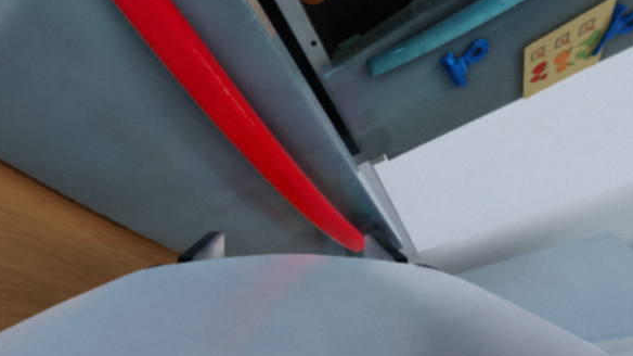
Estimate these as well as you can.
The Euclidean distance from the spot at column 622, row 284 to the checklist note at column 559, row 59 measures 1726 mm.
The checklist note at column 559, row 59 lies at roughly 285 mm from the camera.
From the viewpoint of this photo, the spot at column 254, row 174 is 162 mm away.
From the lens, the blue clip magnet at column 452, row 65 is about 265 mm away.
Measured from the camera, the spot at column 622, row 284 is 1260 mm away.
